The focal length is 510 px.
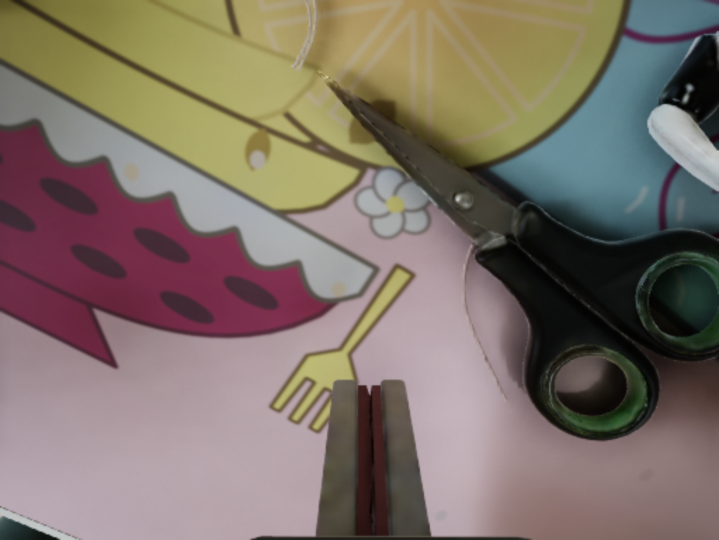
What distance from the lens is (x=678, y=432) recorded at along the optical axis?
148 mm

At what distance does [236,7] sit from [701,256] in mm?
128

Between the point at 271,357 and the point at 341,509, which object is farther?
the point at 271,357

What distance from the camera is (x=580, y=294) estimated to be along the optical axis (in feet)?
0.423

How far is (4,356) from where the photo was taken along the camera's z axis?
0.150 m

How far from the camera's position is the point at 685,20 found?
118mm

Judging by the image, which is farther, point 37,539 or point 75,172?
point 37,539

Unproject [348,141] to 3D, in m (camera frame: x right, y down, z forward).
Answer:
(-0.003, -0.033, 0.129)

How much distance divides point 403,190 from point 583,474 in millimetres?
102

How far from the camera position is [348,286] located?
0.140 meters

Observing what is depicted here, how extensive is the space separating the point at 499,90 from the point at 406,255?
47mm

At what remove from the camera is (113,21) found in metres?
0.124

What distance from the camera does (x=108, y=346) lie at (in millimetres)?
148

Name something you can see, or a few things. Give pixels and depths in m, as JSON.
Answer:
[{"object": "black scissors", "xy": [559, 319], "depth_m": 0.130}]

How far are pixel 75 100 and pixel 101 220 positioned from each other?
1.22 inches

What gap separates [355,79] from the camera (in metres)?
0.125

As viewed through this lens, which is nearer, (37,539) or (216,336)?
(216,336)

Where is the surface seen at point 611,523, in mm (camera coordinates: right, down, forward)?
(78, 79, 157)
